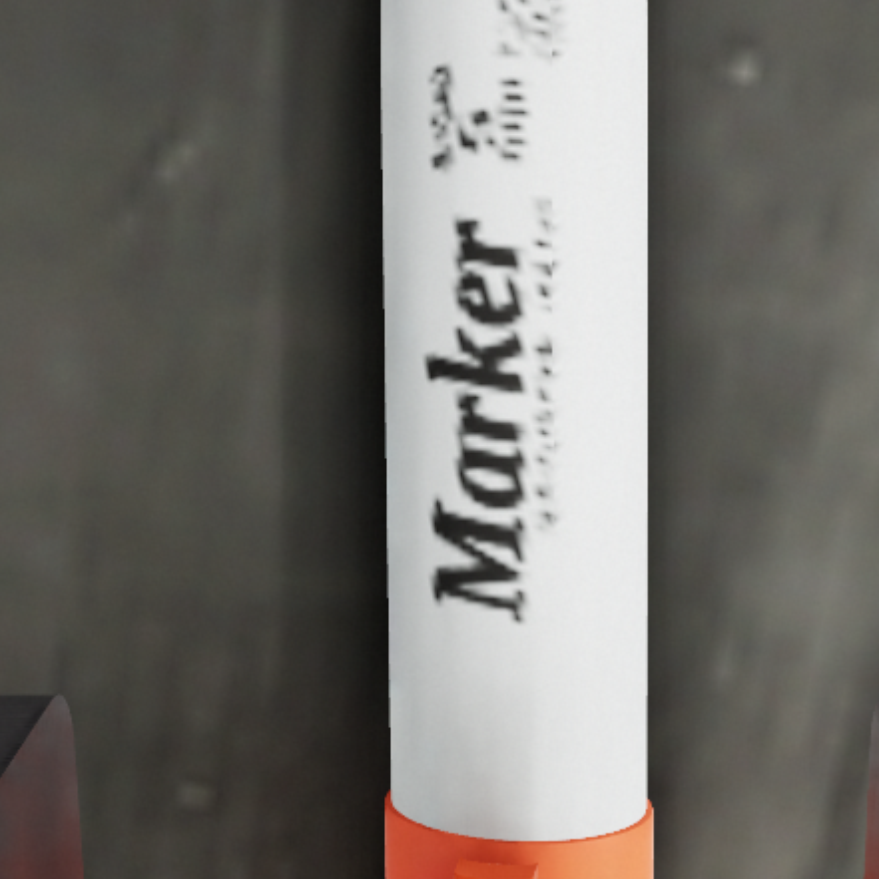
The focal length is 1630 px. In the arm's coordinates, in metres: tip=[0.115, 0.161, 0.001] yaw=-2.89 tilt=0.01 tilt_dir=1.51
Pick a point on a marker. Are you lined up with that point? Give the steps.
Marker: pixel (499, 756)
Where the gripper would land: (484, 673)
Error right in the image ≈ 0.001 m
Error up in the image ≈ -0.008 m
Image right, in the arm's axes = (cos(yaw), sin(yaw)) = (cos(-2.89), sin(-2.89)) = (-0.969, -0.249)
Image up, in the arm's axes = (-sin(yaw), cos(yaw)) = (0.249, -0.969)
Move = error right × image right + error up × image up = 0.001 × (-0.969, -0.249) + (-0.008) × (0.249, -0.969) = (-0.003, 0.008) m
New position = tip + move = (0.115, 0.161) + (-0.003, 0.008) = (0.112, 0.169) m
Length of the move = √((-0.003)² + 0.008²) = 0.009 m
Lined up (within 0.02 m)? 0.009 < 0.02, so yes
